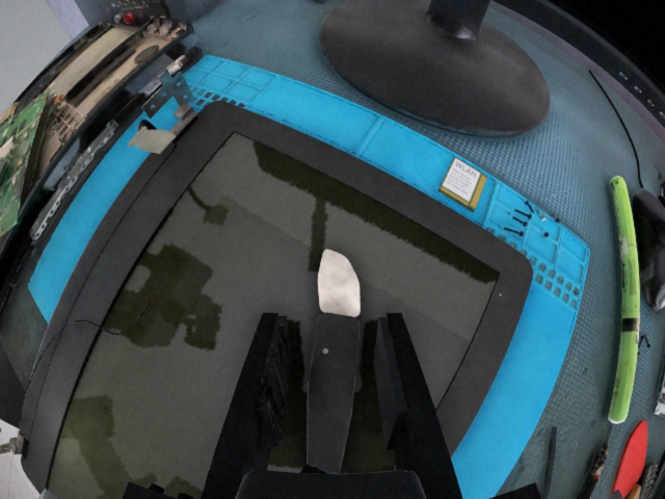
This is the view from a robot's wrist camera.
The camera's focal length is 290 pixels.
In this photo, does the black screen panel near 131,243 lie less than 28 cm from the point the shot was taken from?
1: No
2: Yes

2: Yes

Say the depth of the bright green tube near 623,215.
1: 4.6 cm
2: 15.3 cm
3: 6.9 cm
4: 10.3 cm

2: 15.3 cm

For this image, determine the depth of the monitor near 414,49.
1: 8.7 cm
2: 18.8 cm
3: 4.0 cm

2: 18.8 cm

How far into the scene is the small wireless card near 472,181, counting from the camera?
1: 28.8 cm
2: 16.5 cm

2: 16.5 cm

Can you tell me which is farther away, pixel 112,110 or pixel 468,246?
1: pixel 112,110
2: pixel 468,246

1: pixel 112,110

